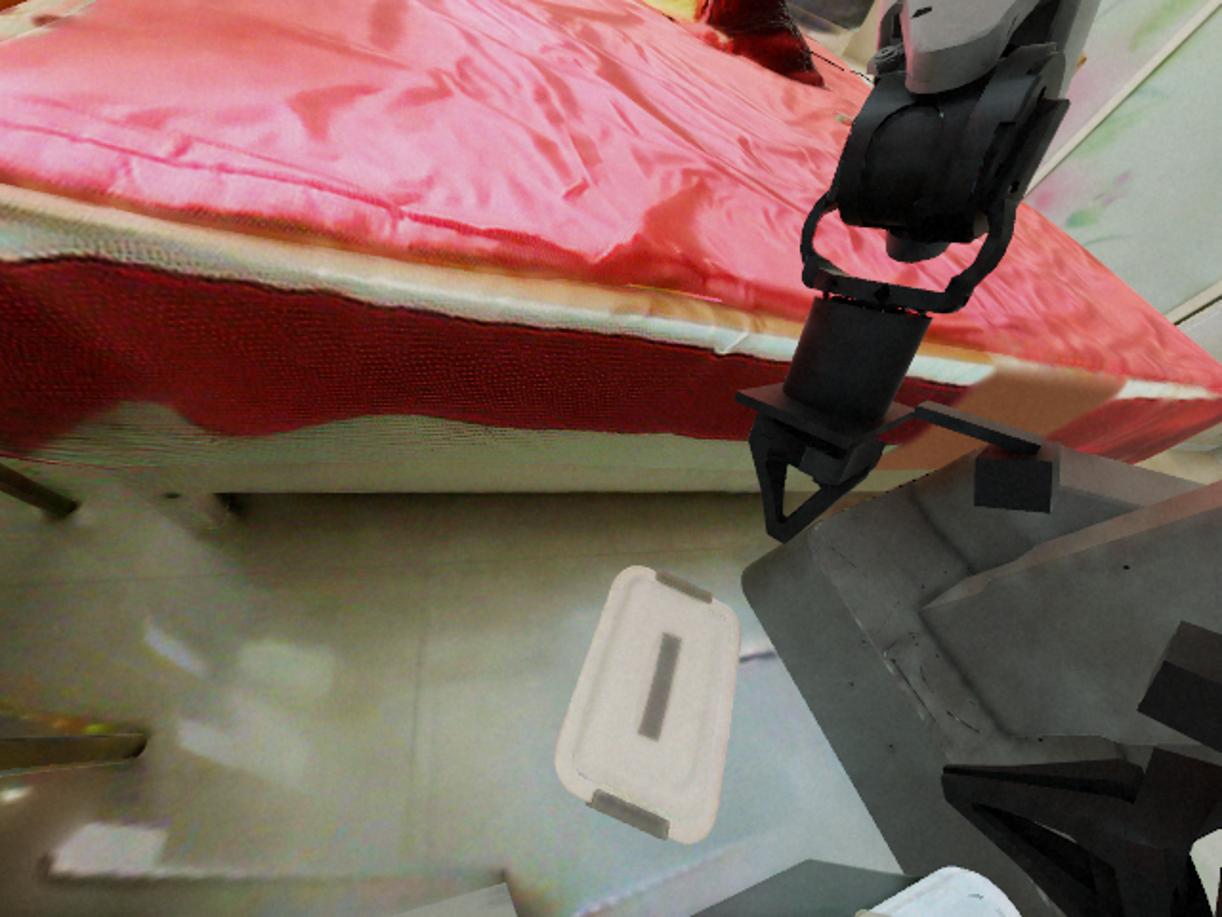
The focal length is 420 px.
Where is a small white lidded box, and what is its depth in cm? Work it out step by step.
Position in the image: (610, 807)
Edge pixels: (594, 798), (667, 830)
Size in pixels = sqrt((667 - 594)**2 + (830 - 798)**2) = 80 px
Real size ~ 8.7 cm
Depth = focal length * real size / size in pixels = 420 * 8.7 / 80 = 45.7 cm
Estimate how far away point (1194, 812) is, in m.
0.17
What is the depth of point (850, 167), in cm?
19.2
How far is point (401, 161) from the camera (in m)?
0.37
